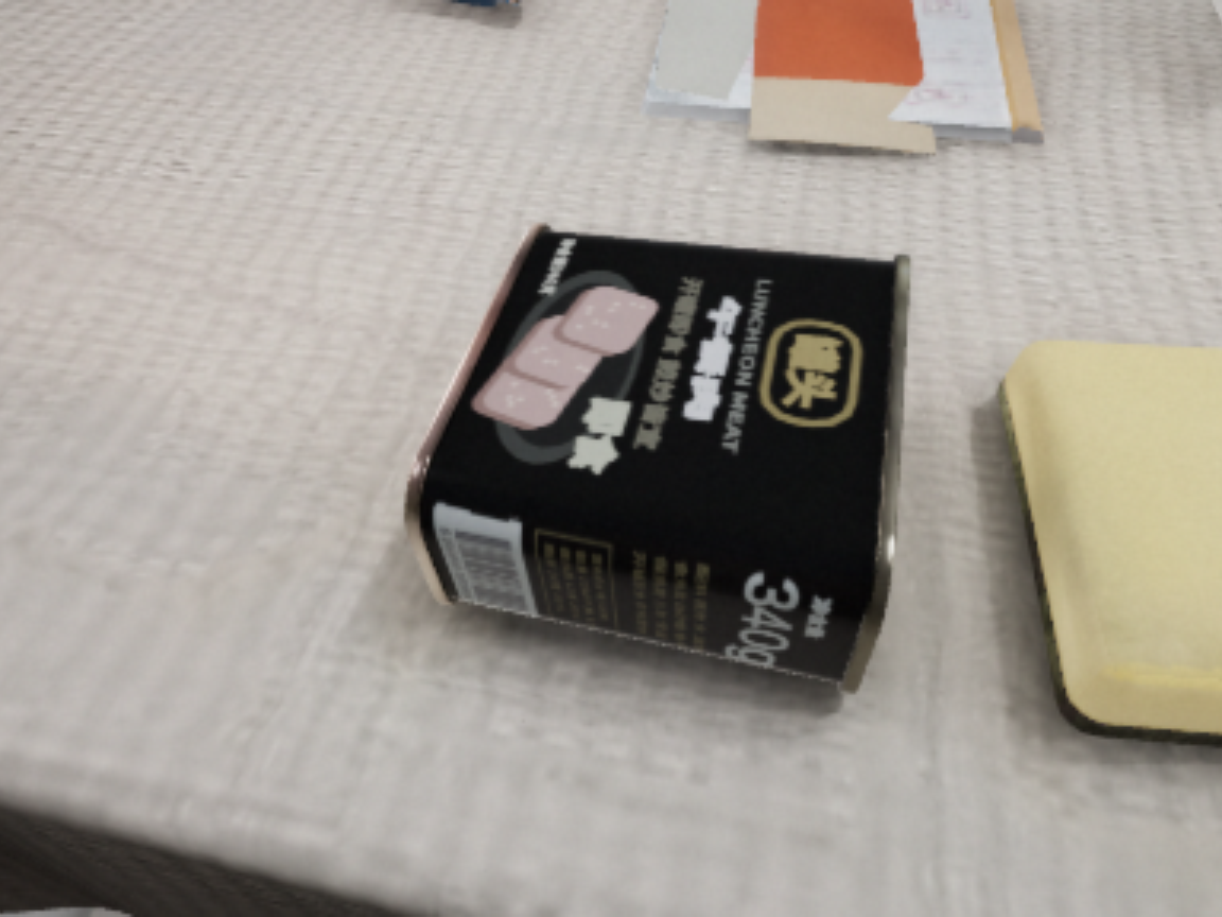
Of the black container and the notebook at x=978, y=65, the one in front from the camera's view is the black container.
Seen from the camera, the yellow sponge lies at a depth of 18.4 cm.
Edge to edge, the black container spans 8.8 cm.
